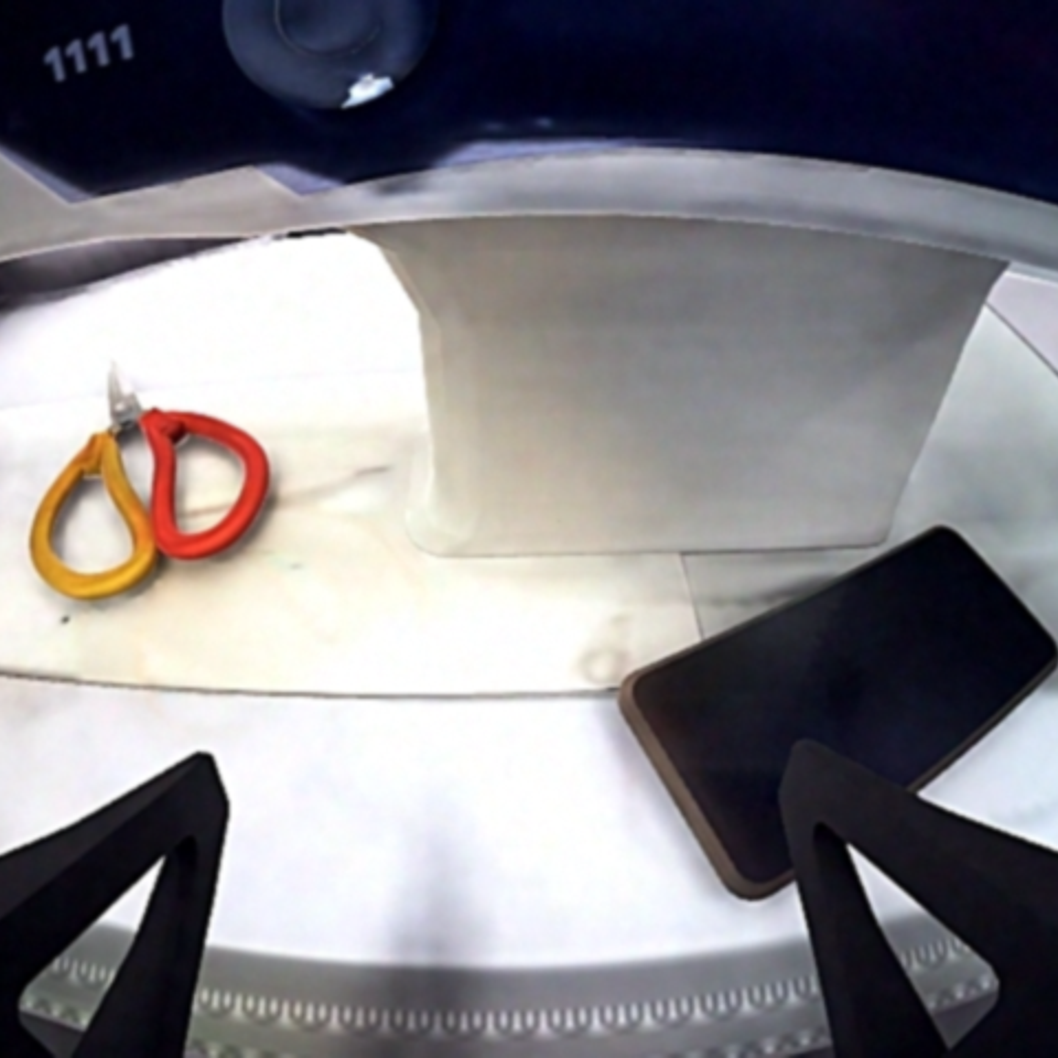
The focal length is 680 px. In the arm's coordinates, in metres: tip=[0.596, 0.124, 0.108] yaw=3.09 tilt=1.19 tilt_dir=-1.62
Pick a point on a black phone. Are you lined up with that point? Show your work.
Black phone: at (907, 697)
Where the gripper would land if it went straight down: (505, 889)
Gap right in the image ≈ 0.127 m
Gap up in the image ≈ 0.043 m
Image right, in the arm's axes = (cos(yaw), sin(yaw)) = (cos(3.09), sin(3.09)) = (-0.999, 0.052)
Image up, in the arm's axes = (-sin(yaw), cos(yaw)) = (-0.052, -0.999)
Move = gap right × image right + gap up × image up = 0.127 × (-0.999, 0.052) + 0.043 × (-0.052, -0.999) = (-0.129, -0.036) m
Target = tip + move = (0.596, 0.124) + (-0.129, -0.036) = (0.467, 0.088) m
Distance to move = √((-0.129)² + (-0.036)²) = 0.134 m
Lined up (within 0.02 m)? 0.134 ≥ 0.02, so no
